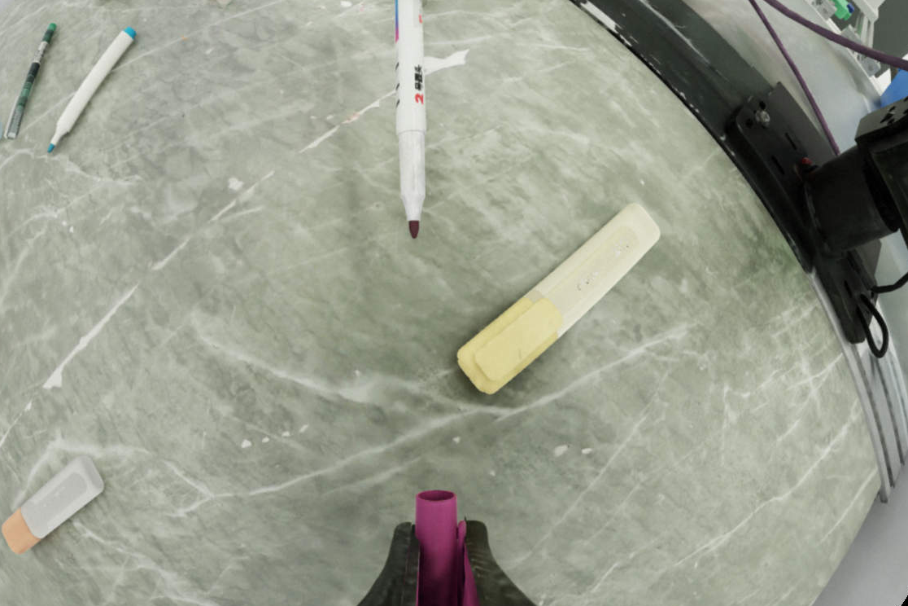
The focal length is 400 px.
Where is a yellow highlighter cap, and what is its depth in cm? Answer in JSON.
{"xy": [494, 349], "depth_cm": 15.6}
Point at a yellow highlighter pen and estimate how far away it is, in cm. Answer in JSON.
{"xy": [624, 229], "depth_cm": 17.3}
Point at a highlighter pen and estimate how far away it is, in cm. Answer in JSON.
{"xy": [50, 504], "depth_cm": 13.3}
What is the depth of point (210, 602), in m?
0.14
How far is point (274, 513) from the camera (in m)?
0.16
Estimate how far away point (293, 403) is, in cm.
16.8
